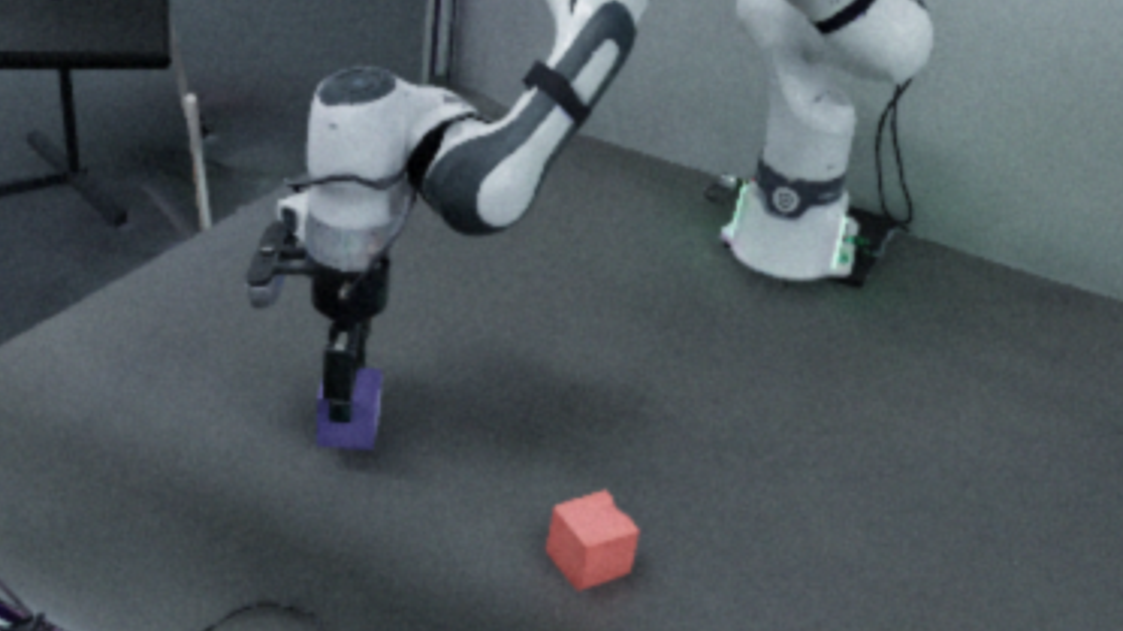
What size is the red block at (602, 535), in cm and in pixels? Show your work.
True span ≈ 9.0 cm
Edges: (549, 553), (634, 525)
Span in pixels = sqrt((634 - 549)^2 + (553 - 525)^2) = 89 px
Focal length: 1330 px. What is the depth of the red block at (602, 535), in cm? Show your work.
Distance from the camera = focal length * true span / span in pixels = 1330 * 9.0 / 89 = 134.5 cm
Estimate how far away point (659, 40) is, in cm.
199.8
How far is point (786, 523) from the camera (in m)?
1.365
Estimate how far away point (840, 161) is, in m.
1.708
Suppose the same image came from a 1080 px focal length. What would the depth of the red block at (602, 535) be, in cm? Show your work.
Distance from the camera = focal length * true span / span in pixels = 1080 * 9.0 / 89 = 109.2 cm
